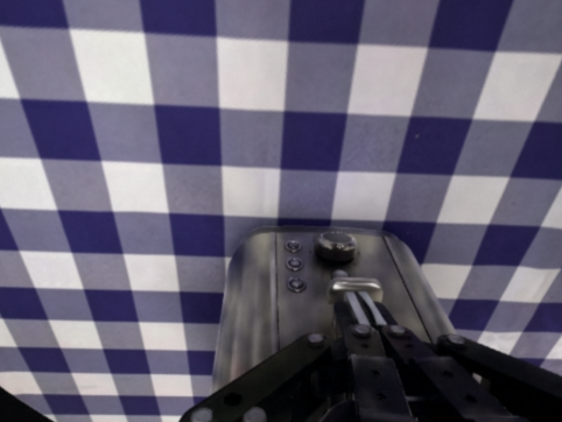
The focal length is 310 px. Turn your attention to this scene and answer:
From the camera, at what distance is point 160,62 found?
200mm

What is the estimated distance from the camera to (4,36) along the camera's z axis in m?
0.191

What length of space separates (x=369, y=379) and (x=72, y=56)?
0.777 ft

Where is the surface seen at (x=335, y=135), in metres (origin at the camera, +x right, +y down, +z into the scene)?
(0.037, -0.052, 0.224)

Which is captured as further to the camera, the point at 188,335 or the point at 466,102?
the point at 188,335

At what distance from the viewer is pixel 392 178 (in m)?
0.239

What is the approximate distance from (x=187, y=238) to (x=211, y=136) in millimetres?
87

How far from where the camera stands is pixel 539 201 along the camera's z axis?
252mm

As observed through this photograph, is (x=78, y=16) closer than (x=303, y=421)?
No

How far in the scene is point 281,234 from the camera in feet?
0.745

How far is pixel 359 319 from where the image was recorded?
0.415 ft

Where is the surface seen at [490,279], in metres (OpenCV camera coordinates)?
(0.189, 0.063, 0.286)

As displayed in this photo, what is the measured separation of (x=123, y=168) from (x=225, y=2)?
12.8 cm

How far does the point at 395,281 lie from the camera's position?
0.195m

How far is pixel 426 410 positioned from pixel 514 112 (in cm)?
22.2

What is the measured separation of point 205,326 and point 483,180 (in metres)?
0.272

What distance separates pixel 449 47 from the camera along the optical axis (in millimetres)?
203

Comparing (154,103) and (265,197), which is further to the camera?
(265,197)

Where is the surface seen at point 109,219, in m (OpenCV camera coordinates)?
(-0.138, 0.008, 0.246)

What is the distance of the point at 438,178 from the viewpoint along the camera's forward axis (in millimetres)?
241

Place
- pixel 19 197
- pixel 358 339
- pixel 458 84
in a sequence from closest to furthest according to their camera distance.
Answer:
pixel 358 339, pixel 458 84, pixel 19 197

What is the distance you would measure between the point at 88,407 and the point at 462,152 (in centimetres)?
47.1

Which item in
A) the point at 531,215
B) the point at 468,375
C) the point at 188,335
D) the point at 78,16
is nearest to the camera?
the point at 468,375
